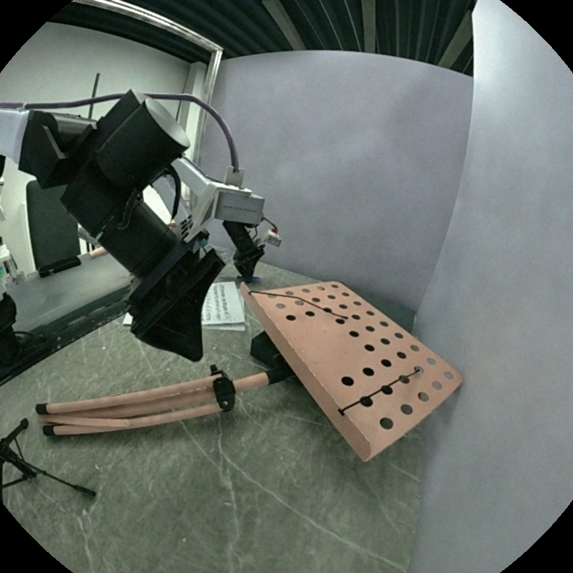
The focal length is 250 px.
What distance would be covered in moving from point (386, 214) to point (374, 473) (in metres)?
0.732

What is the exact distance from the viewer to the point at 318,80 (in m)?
0.660

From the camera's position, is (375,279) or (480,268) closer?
(480,268)

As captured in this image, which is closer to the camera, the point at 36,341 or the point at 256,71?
the point at 36,341

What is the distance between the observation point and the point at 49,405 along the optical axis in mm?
206

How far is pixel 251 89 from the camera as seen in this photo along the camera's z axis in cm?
75.9

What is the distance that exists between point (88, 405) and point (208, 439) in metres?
0.183

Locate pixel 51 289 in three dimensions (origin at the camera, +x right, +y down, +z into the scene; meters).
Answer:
(-0.739, 0.008, 0.526)

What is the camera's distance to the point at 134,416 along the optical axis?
29.6 cm

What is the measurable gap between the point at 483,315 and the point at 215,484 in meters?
0.495

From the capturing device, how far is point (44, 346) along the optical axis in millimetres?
322

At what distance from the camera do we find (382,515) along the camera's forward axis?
0.211 m

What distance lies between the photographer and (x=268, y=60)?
68.4 centimetres

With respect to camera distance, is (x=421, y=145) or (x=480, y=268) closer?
(x=480, y=268)

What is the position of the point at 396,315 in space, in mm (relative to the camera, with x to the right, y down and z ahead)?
(313, 82, 650)

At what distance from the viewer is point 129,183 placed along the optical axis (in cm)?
14.6

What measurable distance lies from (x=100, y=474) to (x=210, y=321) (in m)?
0.408
